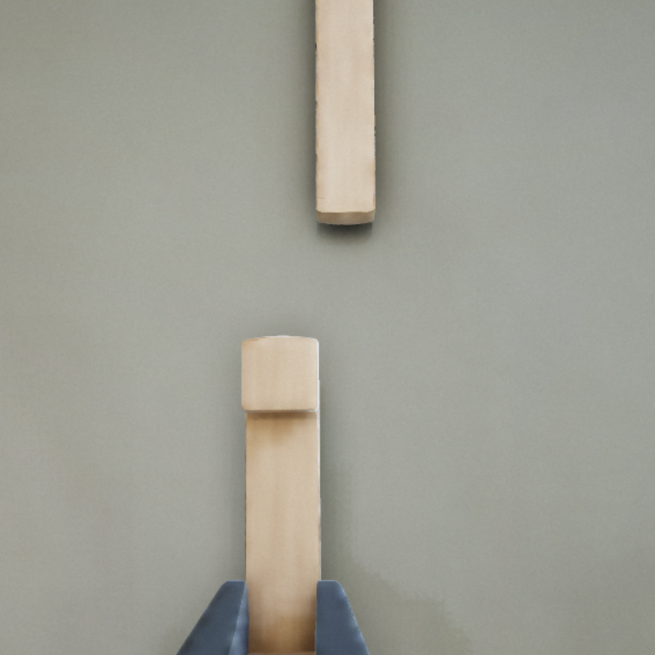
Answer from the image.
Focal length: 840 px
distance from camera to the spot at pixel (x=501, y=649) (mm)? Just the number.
157
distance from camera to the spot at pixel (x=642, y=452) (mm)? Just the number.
163
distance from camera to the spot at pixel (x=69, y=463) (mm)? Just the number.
164
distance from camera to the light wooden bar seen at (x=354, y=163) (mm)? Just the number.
161
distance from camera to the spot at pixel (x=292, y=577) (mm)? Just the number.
123
